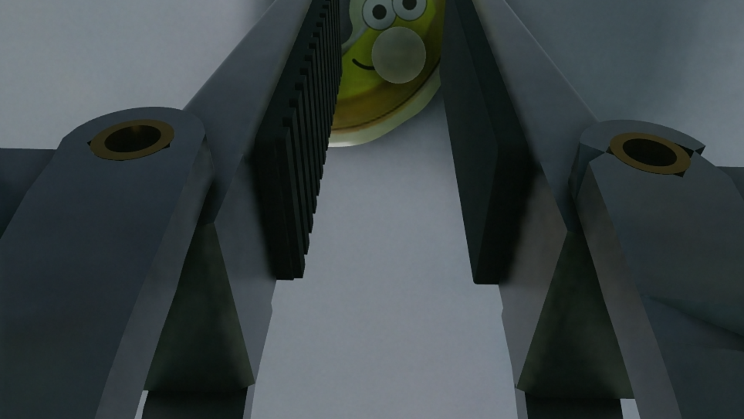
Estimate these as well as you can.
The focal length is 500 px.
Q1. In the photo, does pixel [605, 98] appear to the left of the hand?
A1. no

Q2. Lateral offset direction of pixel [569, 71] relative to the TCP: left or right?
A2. Looks like right.

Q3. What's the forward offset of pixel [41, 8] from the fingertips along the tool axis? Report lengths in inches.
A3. 1.0 inches forward.

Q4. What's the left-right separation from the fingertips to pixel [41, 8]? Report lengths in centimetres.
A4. Estimate: 8.7 centimetres left.

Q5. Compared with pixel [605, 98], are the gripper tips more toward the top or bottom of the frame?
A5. The gripper tips are closer to the top edge than pixel [605, 98].

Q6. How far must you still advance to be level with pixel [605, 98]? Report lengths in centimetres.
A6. 1.7 centimetres from the fingertips.

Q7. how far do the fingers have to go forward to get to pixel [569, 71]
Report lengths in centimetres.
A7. Approx. 2.0 centimetres.

